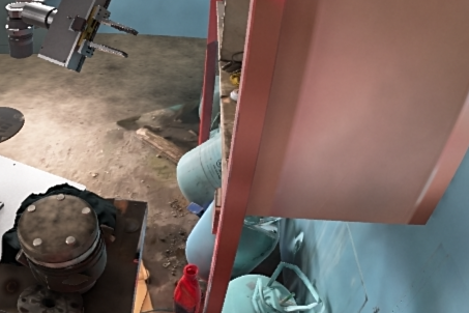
The true width of the round metal cover is 0.12 m.
